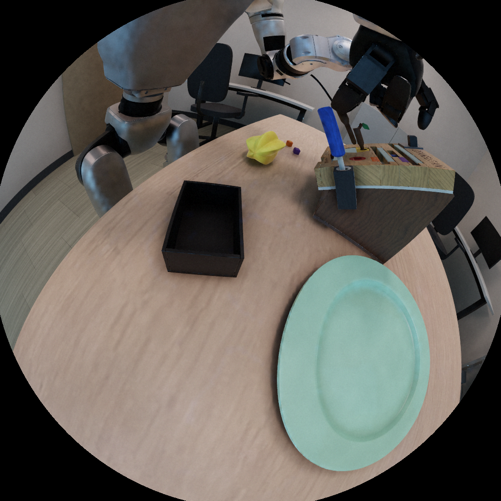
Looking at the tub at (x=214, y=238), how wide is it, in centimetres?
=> 6.0 cm
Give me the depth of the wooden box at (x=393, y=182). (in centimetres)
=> 14.3 cm
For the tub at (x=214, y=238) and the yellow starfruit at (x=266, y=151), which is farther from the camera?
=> the yellow starfruit
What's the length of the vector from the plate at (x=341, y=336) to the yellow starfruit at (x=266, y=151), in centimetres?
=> 26.4 cm
